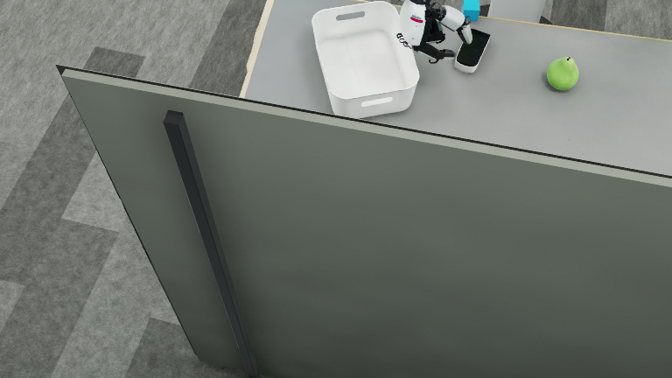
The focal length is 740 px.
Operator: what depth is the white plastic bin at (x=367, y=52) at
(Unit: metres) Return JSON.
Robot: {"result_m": 1.78}
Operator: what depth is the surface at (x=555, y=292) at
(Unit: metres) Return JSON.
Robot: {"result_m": 1.33}
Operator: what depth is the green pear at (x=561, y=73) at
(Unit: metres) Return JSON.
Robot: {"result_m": 1.67}
